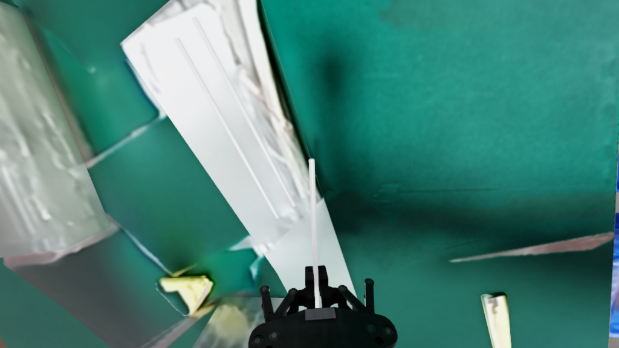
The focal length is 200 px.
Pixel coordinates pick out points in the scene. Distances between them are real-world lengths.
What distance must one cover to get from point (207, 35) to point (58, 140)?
22.2cm

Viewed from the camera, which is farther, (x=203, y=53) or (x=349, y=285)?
(x=349, y=285)

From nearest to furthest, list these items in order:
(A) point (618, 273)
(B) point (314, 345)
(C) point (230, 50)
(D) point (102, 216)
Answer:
(B) point (314, 345) → (C) point (230, 50) → (D) point (102, 216) → (A) point (618, 273)

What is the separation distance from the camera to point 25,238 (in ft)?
0.768

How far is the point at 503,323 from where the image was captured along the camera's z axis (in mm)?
246

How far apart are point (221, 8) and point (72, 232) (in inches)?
12.20

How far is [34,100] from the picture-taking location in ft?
0.717

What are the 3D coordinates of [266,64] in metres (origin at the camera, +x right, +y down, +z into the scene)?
(-0.044, -0.111, 0.200)

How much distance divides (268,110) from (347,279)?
0.228m

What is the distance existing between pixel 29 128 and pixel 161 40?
0.173 m

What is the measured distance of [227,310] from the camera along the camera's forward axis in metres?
0.266

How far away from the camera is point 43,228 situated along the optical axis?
0.746 ft

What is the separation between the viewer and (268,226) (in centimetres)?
24.7

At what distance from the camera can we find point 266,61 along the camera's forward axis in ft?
0.653

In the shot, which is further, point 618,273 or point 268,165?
point 618,273

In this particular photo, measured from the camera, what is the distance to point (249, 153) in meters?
0.226

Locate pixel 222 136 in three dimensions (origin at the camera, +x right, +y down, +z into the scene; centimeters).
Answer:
(-9.8, -4.2, 22.4)
